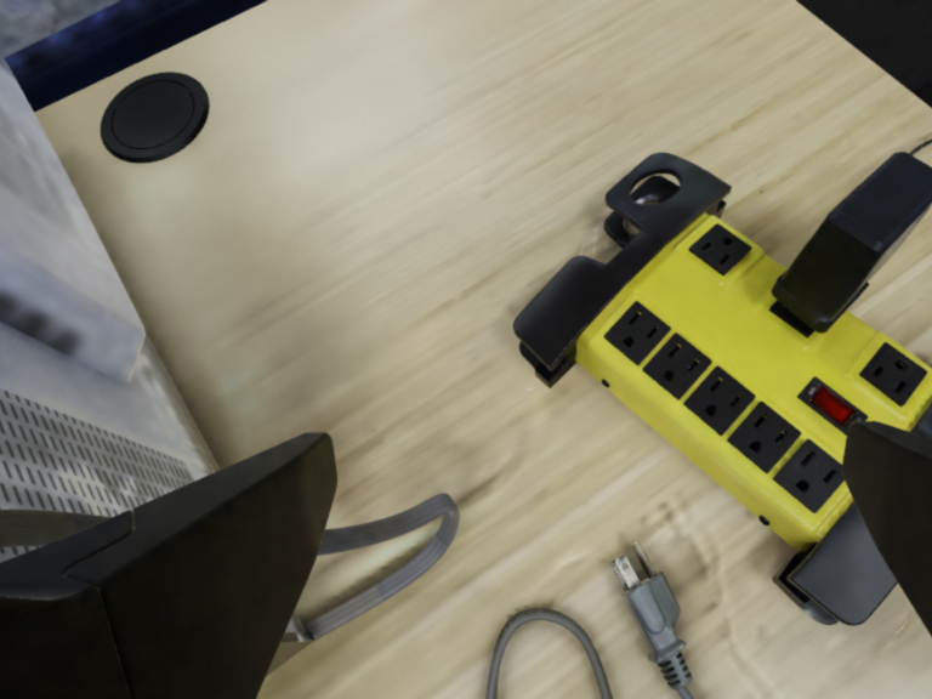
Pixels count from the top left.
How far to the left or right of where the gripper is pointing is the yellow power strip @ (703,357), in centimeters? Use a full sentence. Laterally, the yellow power strip @ (703,357) lies away from the gripper tips by 7.9 cm right.
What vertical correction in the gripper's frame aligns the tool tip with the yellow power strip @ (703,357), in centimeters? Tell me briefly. It's 6.4 cm down in the gripper's frame.
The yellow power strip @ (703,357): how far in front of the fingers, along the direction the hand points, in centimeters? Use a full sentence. Depth-wise, along the approach, the yellow power strip @ (703,357) lies in front of the fingers by 22.6 cm.
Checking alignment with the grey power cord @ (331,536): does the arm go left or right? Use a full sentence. The side of the gripper that the grey power cord @ (331,536) is on is the left.
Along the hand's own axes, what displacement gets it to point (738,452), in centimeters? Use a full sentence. Move the gripper 9.3 cm right, 10.5 cm down and 19.7 cm forward.
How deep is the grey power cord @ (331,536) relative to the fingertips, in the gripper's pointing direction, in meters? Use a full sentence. To be level with the grey power cord @ (331,536), the gripper must still advance 0.120 m.
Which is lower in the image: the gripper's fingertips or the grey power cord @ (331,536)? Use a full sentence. The grey power cord @ (331,536) is lower in the image.
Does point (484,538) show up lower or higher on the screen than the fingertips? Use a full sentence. In the shot, point (484,538) appears lower than the fingertips.
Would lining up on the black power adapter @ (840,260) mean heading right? Yes
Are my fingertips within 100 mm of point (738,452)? No
